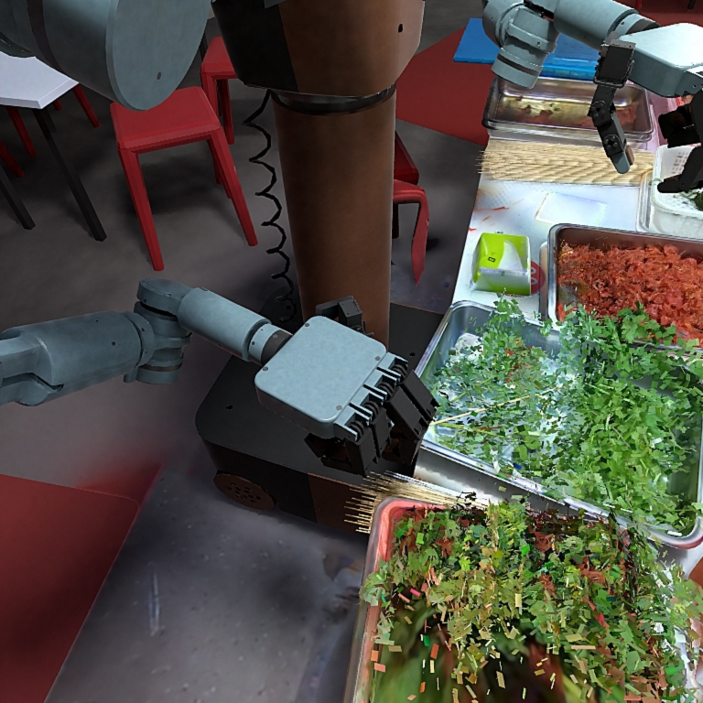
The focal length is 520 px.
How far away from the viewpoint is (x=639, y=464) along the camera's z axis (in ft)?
2.081

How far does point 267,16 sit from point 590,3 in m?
0.377

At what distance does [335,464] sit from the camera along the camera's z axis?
511mm

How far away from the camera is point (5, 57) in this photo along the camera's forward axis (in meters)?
1.623

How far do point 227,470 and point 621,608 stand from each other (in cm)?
81.4

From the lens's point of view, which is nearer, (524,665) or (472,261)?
(524,665)

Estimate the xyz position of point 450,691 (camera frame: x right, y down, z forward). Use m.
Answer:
(0.081, 0.276, 0.426)

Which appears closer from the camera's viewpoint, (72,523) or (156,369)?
(156,369)

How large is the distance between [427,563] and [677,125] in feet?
1.756

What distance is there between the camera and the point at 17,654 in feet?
3.351

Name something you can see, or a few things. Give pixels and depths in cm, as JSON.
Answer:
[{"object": "green tissue pack", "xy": [514, 265], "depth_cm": 81.7}]

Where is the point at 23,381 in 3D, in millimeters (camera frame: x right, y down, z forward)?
(-261, 24, 418)

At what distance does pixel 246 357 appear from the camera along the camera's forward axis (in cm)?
53.2

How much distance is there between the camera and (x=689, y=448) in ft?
1.935

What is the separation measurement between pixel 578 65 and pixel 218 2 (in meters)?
1.071

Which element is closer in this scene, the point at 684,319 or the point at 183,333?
the point at 183,333

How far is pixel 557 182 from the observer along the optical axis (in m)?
1.054

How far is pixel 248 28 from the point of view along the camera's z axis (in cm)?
51.5
